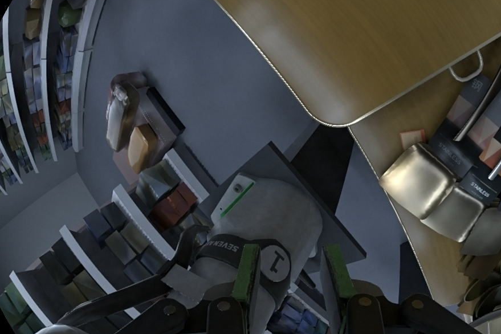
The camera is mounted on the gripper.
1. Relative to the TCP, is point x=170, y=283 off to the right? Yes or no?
No
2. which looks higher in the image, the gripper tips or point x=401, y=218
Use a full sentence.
Point x=401, y=218 is higher in the image.
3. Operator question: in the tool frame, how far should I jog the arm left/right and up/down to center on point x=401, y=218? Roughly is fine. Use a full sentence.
It's 20 cm right and 9 cm down in the gripper's frame.
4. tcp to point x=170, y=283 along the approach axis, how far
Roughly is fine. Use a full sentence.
Counting only the direction the gripper points, point x=170, y=283 is ahead of the jaw tips by 5 cm.
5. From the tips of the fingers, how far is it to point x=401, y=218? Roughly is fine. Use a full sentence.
Distance from the claw tips to point x=401, y=218 is estimated at 30 cm.
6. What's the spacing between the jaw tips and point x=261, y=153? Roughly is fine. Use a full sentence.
From the fingertips, the distance to point x=261, y=153 comes to 20 cm.
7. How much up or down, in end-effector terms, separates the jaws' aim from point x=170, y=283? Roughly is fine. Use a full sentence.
From the hand camera's perspective, point x=170, y=283 is offset from the gripper centerline by 8 cm down.
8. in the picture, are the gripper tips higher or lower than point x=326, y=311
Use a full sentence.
In the picture, the gripper tips appear higher than point x=326, y=311.
